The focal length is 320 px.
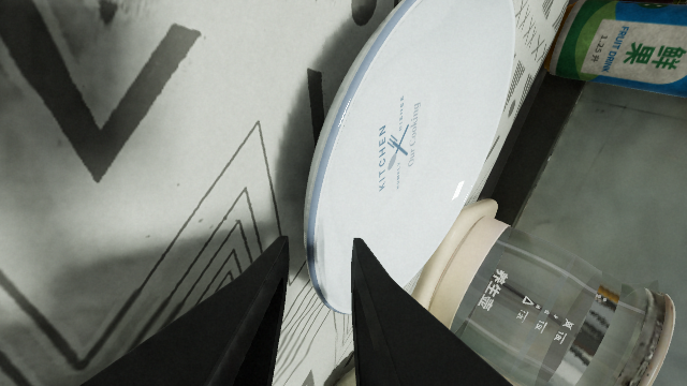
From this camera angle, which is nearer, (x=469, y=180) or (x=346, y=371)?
(x=469, y=180)

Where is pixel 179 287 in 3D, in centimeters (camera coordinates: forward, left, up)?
(11.2, 5.7, -3.3)

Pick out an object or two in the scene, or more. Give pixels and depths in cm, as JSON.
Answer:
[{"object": "kettle", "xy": [649, 359], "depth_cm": 23.6}]

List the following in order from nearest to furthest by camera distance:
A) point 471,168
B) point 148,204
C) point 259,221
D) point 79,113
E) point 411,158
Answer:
point 79,113 → point 148,204 → point 259,221 → point 411,158 → point 471,168

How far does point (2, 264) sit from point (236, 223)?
60 mm

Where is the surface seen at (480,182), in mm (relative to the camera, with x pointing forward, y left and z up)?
(353, -151, 11)

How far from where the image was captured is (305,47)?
0.360ft

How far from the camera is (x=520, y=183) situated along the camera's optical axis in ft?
1.400

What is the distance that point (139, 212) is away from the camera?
0.297 feet

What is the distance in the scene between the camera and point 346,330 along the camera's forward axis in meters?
0.242

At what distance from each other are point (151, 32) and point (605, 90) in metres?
0.470

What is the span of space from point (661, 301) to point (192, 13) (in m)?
0.377

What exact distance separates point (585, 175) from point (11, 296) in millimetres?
496

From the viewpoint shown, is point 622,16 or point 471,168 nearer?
point 471,168

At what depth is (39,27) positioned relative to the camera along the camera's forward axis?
61 mm

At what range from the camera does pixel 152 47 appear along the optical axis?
0.077m

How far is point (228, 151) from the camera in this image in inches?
4.10

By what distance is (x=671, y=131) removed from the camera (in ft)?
1.133
